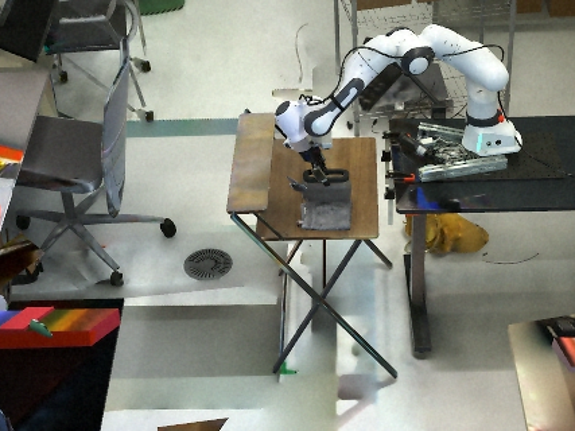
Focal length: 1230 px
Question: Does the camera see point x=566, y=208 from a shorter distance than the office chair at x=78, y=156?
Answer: Yes

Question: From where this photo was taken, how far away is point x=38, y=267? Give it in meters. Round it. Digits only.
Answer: 5.4

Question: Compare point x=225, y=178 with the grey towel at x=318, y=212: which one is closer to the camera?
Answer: grey towel at x=318, y=212

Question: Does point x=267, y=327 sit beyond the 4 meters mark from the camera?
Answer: Yes

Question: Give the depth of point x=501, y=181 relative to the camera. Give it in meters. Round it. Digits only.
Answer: 4.6

